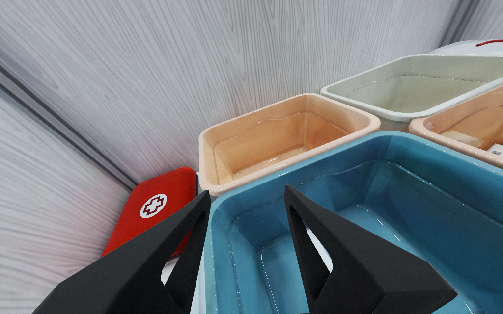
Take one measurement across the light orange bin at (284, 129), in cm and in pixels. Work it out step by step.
Actual size ≈ 32.2 cm
Edges: (198, 168), (350, 106)
Apparent size = √((350 − 198)² + (168 − 106)²) = 164 px
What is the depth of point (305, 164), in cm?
21.8
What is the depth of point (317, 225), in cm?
6.4
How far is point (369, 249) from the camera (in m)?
0.04
